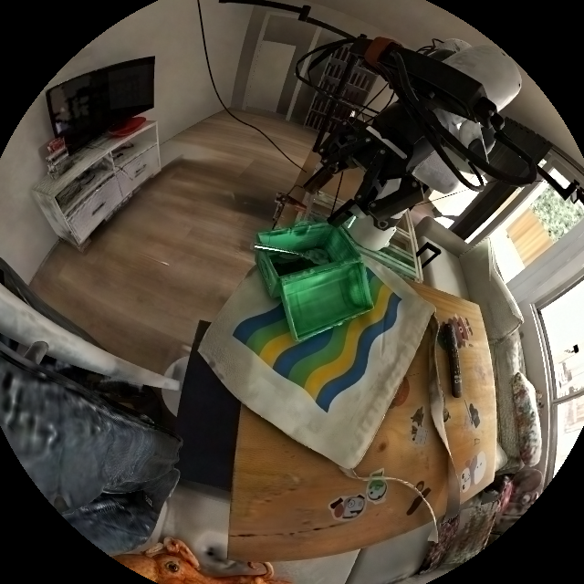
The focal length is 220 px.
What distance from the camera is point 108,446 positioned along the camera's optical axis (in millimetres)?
107

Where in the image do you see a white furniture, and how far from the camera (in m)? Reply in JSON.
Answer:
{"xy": [136, 172], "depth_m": 1.351}

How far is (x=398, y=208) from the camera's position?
0.193 meters

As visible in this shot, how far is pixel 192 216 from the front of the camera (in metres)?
1.557

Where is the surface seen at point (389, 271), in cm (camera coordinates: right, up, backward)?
(19.2, 4.0, -40.6)

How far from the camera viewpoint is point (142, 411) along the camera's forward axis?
2.724ft

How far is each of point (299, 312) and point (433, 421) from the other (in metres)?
0.301

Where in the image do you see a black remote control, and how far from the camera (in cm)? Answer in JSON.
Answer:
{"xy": [449, 338], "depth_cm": 36.0}

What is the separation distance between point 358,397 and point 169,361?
1104 millimetres

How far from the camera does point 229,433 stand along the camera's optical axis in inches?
24.32

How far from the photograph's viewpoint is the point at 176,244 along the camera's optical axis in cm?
140.1

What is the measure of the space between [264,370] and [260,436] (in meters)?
0.085

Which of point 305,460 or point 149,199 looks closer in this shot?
point 305,460

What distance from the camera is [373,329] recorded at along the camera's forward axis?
330 millimetres

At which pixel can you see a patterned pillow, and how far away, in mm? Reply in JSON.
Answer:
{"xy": [519, 382], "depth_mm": 819}

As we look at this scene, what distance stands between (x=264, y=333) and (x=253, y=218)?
1.585 metres

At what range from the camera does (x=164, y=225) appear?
1.446 meters

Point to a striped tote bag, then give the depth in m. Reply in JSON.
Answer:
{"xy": [343, 386], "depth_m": 0.277}

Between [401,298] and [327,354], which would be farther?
[401,298]

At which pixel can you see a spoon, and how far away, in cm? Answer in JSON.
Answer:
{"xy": [318, 260], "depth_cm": 36.2}

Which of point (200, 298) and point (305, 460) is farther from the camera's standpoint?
point (200, 298)

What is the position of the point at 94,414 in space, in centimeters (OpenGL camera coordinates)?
(-15.6, -9.7, -10.5)
